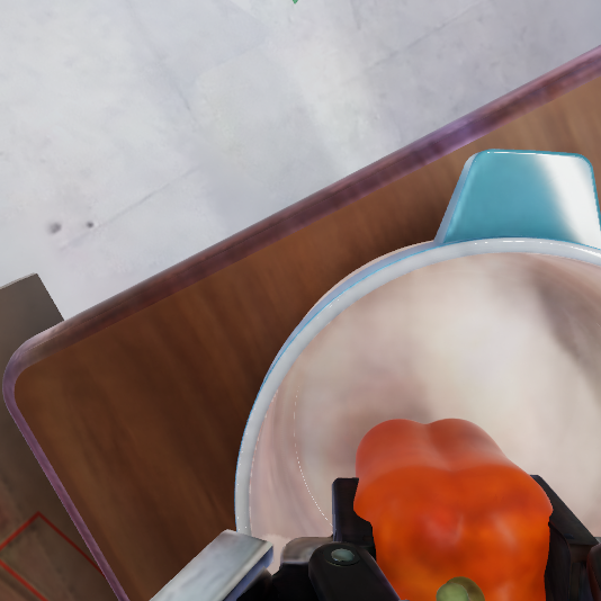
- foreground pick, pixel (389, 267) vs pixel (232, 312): Pixel (389, 267).
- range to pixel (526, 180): 14.4 cm.
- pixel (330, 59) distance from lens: 92.0 cm.
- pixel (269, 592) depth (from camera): 11.2 cm.
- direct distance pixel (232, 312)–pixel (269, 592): 10.7 cm.
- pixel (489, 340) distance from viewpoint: 20.2 cm.
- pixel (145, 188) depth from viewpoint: 96.0 cm.
